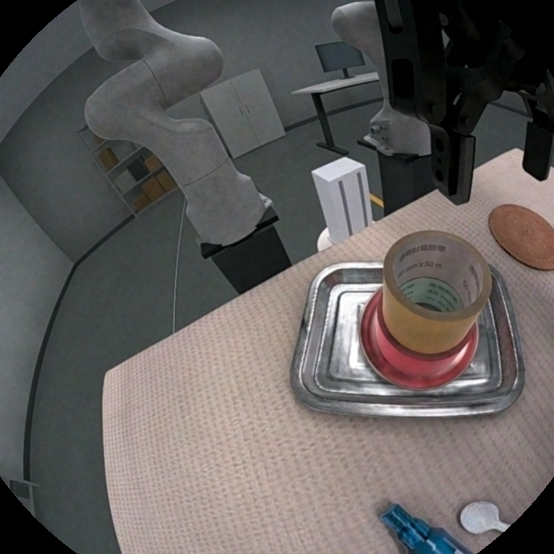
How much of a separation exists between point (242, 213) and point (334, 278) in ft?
0.730

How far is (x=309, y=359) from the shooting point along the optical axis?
24.3 centimetres

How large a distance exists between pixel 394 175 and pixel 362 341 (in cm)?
50.5

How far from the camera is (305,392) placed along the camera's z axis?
21.5 cm

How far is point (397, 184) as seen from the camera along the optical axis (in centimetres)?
54.6

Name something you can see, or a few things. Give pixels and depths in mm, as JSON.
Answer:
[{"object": "red tape", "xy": [423, 366], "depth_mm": 170}, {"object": "yellow tape", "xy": [442, 251], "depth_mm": 175}, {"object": "brown round woven coaster", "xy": [531, 237], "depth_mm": 208}]

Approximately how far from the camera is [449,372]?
17.7 centimetres

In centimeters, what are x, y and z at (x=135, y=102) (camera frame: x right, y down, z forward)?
(-20.8, -25.6, 23.3)

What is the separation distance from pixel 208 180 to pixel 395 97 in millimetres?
353

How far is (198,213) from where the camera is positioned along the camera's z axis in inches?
16.51

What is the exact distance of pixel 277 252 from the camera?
1.624 feet

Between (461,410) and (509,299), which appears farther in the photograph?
(509,299)

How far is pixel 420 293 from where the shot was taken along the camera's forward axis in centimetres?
22.9

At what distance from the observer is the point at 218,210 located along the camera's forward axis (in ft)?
1.333

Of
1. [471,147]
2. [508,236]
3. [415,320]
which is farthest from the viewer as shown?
[508,236]

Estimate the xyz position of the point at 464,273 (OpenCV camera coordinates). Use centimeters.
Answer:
(16.7, -0.4, 16.3)

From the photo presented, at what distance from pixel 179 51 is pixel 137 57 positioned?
109mm
